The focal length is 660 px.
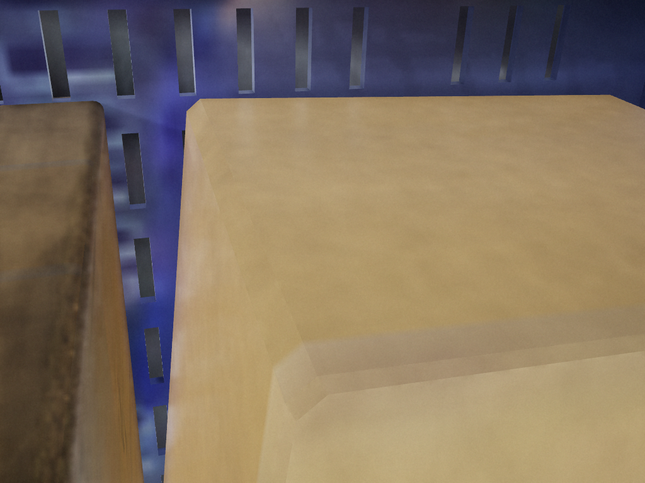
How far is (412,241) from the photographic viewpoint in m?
0.13

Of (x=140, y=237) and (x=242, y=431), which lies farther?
(x=140, y=237)

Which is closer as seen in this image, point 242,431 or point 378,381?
point 378,381

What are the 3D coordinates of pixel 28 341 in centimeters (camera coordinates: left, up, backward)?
(4.2, -1.4, -9.5)

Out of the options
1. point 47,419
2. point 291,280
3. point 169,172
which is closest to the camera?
point 47,419

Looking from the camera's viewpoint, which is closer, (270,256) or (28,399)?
(28,399)

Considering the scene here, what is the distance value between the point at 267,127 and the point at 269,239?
0.07 m

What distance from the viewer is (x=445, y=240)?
0.13m

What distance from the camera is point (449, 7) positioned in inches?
8.52

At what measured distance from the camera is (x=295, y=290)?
0.11m

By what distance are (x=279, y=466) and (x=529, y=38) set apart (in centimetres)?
18.7

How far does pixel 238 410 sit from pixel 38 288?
41 mm

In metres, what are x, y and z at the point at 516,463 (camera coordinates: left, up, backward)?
(-0.031, -0.036, -0.107)

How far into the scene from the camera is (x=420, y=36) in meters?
0.22

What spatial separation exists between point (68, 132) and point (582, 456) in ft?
0.47

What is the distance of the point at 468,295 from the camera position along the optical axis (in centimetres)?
11.1

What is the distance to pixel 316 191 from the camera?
14.6cm

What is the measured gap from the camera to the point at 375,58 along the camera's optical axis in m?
0.22

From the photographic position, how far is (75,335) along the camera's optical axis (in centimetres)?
9.8

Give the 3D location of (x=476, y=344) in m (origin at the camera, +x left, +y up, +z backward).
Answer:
(-0.023, -0.015, -0.098)

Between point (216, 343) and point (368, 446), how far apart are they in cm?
5.9

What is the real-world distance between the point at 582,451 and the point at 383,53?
5.77 inches

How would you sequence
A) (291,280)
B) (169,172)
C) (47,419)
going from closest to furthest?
(47,419) → (291,280) → (169,172)
